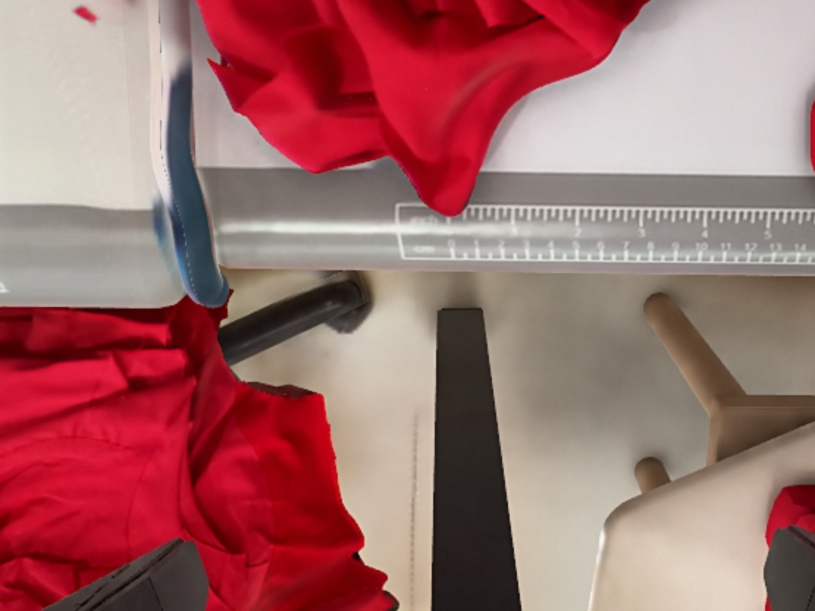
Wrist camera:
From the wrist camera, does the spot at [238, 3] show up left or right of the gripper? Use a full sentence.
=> To grasp the spot at [238, 3], the jaws have to slide left.
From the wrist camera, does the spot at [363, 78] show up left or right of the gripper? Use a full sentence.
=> To grasp the spot at [363, 78], the jaws have to slide left.
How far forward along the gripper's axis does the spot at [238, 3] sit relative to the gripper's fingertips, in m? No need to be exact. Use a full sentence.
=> In the pointing direction, the distance still to close between the jaws and the spot at [238, 3] is 0.23 metres.
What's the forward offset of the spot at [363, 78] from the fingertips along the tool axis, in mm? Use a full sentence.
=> Ignoring sideways offset, the spot at [363, 78] is ahead of the fingertips along the approach axis by 214 millimetres.
